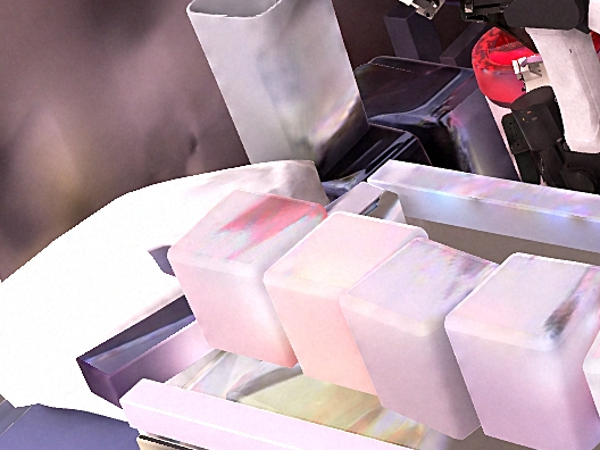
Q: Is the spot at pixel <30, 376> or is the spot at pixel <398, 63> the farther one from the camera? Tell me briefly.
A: The more distant is the spot at pixel <398, 63>.
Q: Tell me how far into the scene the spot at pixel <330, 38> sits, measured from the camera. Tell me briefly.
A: 3.10 m from the camera.
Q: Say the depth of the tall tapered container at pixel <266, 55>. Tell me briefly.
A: It's 3.03 m away.
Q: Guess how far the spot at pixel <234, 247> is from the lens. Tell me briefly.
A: About 2.44 m.
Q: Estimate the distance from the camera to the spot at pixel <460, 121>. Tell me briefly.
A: About 3.21 m.
